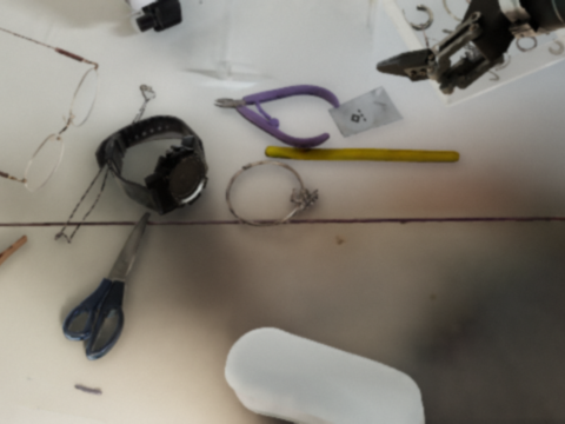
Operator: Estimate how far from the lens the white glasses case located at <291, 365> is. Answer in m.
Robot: 2.37 meters.
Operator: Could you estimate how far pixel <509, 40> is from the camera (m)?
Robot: 2.31 meters.
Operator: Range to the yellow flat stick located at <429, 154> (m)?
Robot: 2.53 meters.
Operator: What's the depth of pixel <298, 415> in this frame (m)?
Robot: 2.38 meters.
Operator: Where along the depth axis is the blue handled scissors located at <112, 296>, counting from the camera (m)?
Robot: 2.46 meters.
